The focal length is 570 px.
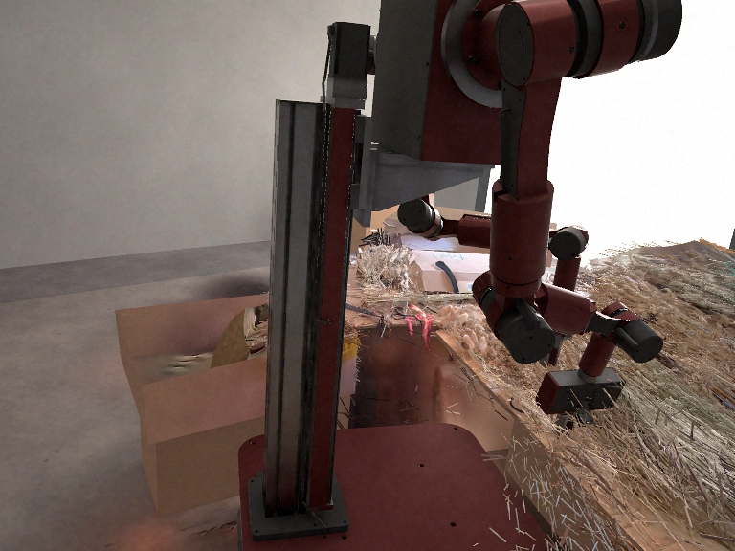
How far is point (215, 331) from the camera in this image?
6.082 ft

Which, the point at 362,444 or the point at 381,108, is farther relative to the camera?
the point at 362,444

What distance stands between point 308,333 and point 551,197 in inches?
20.04

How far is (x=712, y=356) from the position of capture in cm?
134.2

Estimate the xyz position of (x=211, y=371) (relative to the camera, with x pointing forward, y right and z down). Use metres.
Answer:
(1.389, -0.381, 0.234)

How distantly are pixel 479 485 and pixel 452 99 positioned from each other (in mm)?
875

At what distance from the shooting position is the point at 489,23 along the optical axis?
734 mm

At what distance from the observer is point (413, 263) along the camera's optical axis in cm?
200.1

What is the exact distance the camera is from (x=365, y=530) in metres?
1.131

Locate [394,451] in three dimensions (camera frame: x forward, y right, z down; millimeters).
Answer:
(1389, 66, 429)

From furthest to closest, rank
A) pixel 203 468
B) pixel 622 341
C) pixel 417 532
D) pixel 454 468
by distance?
pixel 203 468
pixel 454 468
pixel 417 532
pixel 622 341

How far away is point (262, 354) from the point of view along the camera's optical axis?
1557 millimetres

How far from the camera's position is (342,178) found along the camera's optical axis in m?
0.914

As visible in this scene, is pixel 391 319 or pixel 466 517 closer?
pixel 466 517

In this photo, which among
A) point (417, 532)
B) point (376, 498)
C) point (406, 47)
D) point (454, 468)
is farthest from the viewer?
point (454, 468)

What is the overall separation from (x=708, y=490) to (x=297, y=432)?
0.710 metres

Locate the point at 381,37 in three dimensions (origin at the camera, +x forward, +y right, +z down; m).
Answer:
(1.049, 0.025, -0.437)

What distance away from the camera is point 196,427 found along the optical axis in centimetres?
141.1

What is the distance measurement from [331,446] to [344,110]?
0.607 metres

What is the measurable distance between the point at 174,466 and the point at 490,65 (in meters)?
1.316

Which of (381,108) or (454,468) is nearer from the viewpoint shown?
(381,108)

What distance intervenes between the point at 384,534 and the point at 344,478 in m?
0.182

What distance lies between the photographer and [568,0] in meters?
0.571
